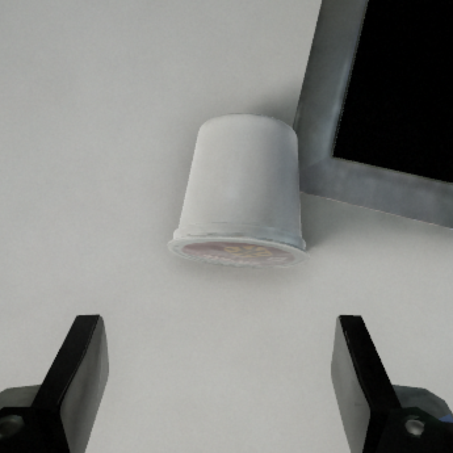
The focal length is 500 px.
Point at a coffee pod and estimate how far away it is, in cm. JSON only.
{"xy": [246, 222], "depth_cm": 15.5}
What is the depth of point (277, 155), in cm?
16.5
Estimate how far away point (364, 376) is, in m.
0.114
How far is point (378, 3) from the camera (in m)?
0.506
